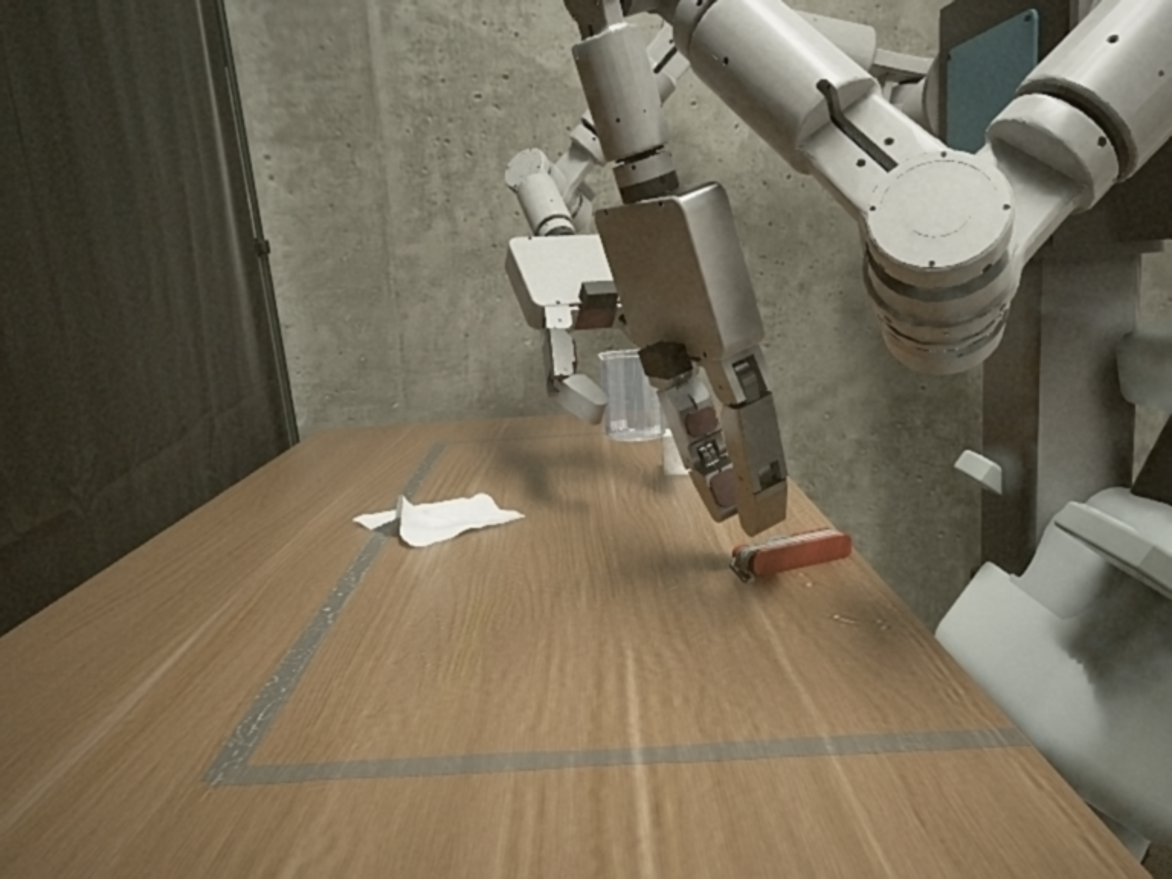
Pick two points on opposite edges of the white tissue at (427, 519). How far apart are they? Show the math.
True size ~ 17.7 cm
Edges: (355, 518), (508, 521)
Size in pixels = sqrt((508 - 355)**2 + (521 - 518)**2) = 153 px
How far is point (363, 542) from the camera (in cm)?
103.5
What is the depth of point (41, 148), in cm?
94.7
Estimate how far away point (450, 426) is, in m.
1.736
